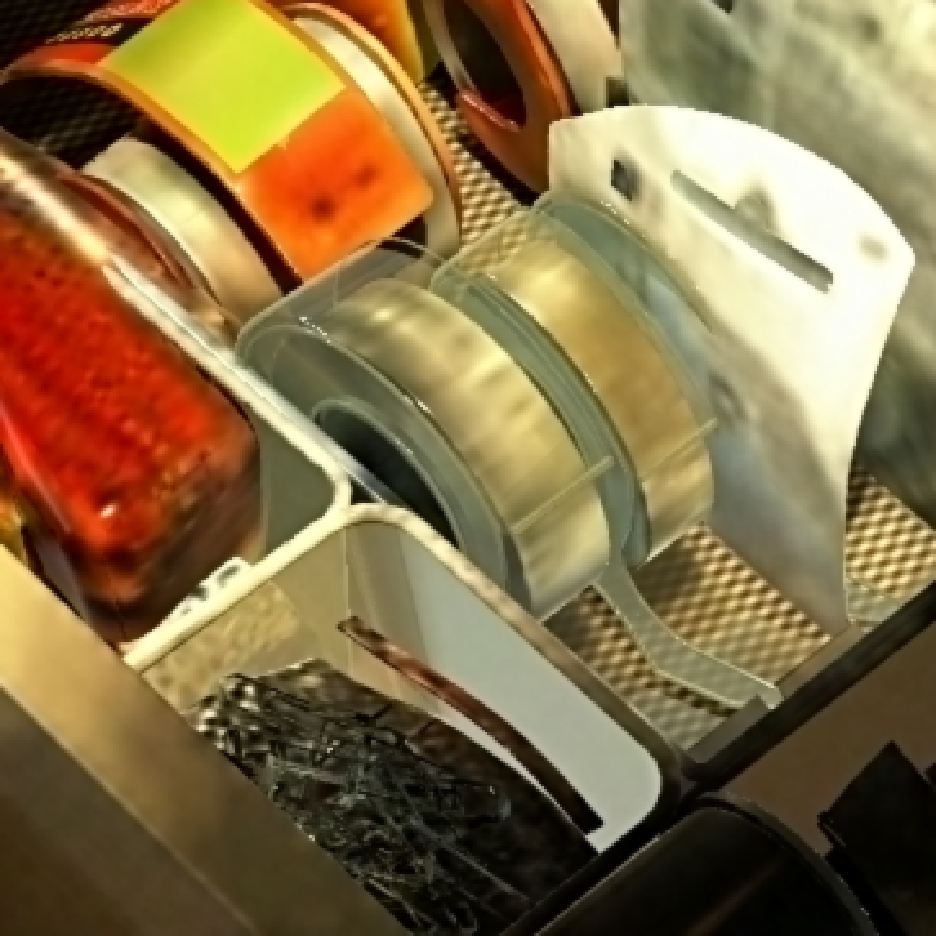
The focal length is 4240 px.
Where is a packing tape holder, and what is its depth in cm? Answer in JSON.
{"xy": [357, 156], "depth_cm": 69.3}
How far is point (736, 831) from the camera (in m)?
0.604
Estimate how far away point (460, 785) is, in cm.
64.5
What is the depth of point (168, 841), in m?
0.516
